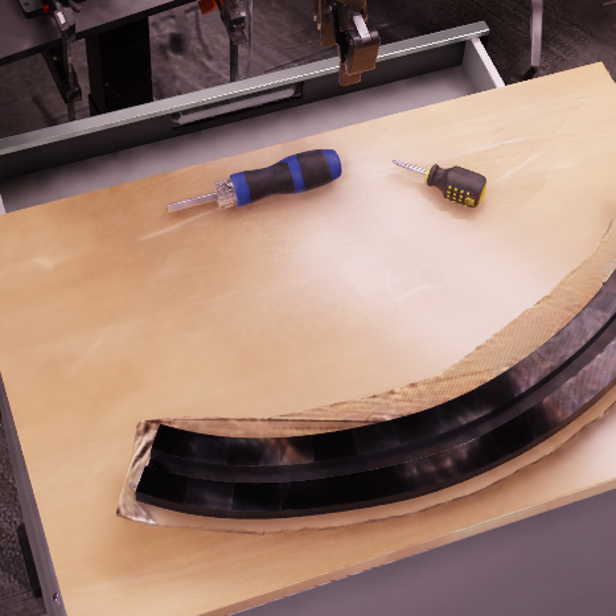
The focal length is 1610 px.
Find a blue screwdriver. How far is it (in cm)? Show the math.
Pixel: (241, 184)
Edge pixels: (168, 212), (341, 160)
Apparent size = √((341 - 168)² + (212 - 160)²) = 181 px
Physical size ≈ 18.1 cm
Depth = focal length × physical size / apparent size = 1610 × 18.1 / 181 = 161.0 cm
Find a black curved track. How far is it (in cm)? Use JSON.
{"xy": [604, 339], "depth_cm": 146.8}
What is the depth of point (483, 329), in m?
1.548
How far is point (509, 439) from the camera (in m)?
1.396
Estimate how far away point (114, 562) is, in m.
1.383
